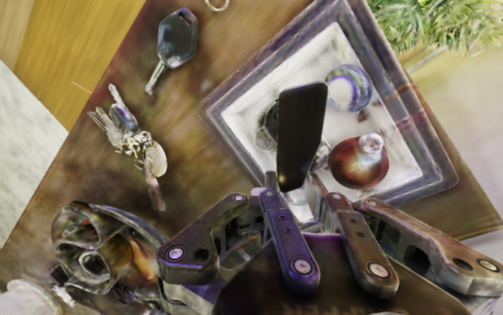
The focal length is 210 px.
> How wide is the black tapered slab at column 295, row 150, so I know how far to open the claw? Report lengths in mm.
Best guess: 30 millimeters.
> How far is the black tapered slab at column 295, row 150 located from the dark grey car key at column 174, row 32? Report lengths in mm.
141 millimeters
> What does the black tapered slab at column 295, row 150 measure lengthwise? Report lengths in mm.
Maybe 76 millimeters.
